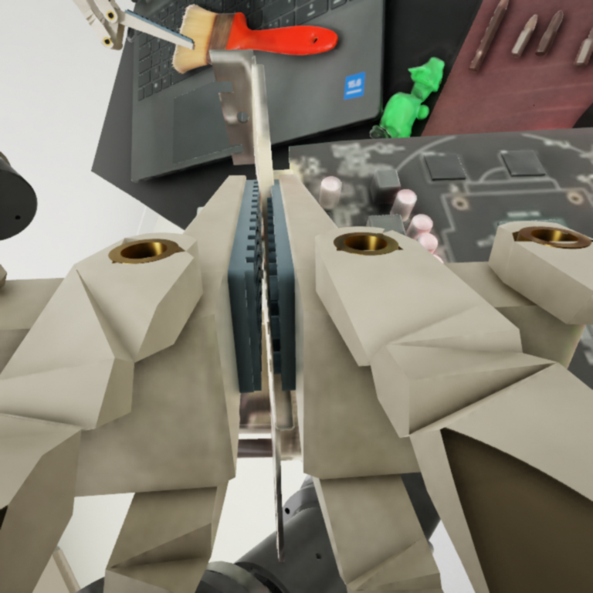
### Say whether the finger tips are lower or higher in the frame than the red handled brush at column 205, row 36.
Lower.

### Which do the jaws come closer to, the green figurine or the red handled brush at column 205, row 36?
The green figurine.

